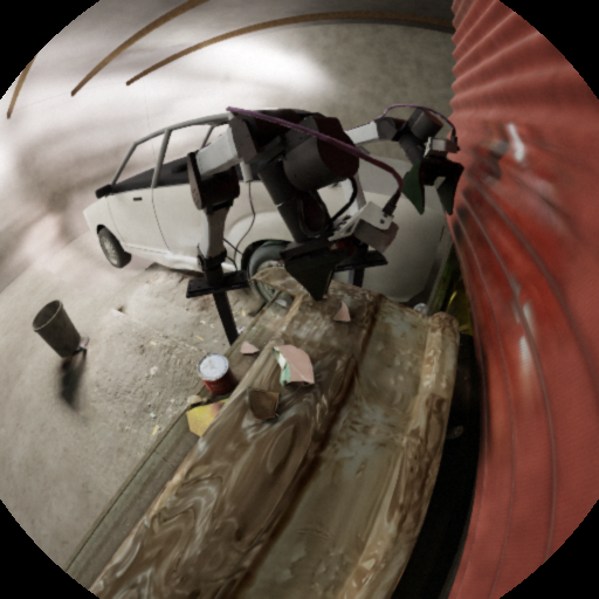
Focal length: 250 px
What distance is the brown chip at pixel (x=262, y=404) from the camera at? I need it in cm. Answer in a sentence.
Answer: It's 26.0 cm away.
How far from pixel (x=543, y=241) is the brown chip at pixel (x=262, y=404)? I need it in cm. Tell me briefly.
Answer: Looks like 39.3 cm.
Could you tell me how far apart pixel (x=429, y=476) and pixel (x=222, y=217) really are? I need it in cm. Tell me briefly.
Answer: ~61.0 cm
